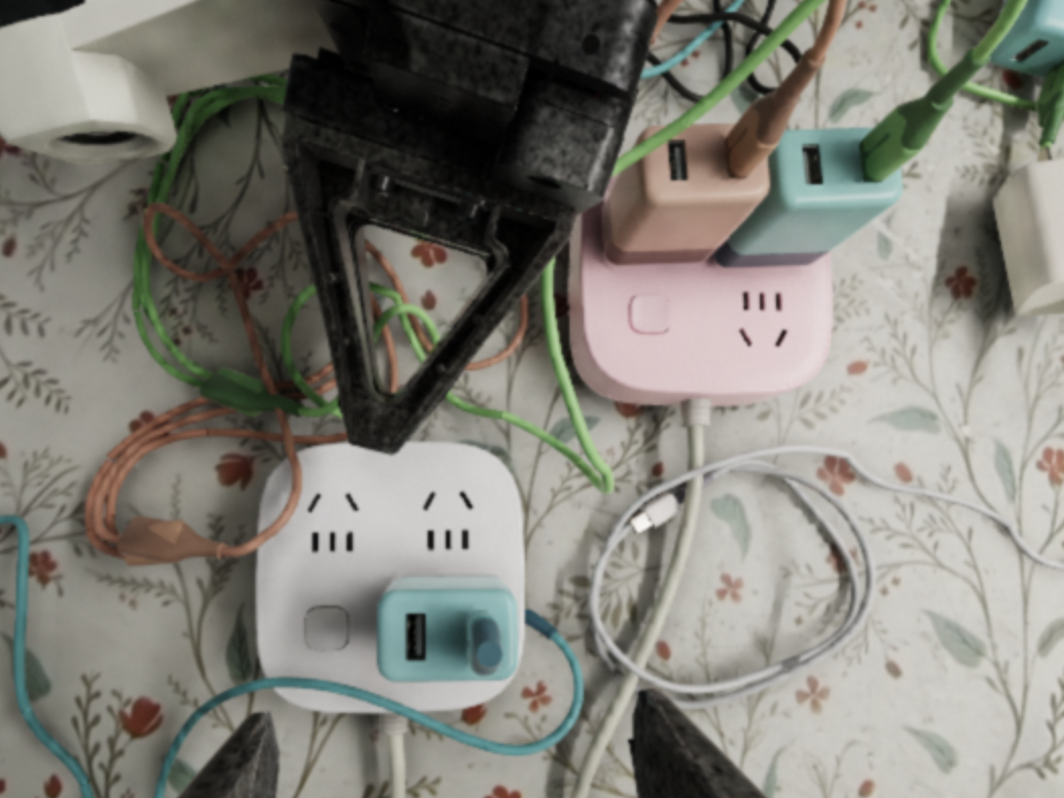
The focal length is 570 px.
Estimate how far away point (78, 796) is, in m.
0.229
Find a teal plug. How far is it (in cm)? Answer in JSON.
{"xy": [483, 636], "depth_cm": 13.9}
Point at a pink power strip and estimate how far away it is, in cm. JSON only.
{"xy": [716, 318], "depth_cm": 22.0}
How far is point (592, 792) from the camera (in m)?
0.234
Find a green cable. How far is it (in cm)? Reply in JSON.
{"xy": [234, 383], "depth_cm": 22.9}
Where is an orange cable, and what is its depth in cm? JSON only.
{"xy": [183, 541], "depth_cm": 19.6}
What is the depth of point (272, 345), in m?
0.247
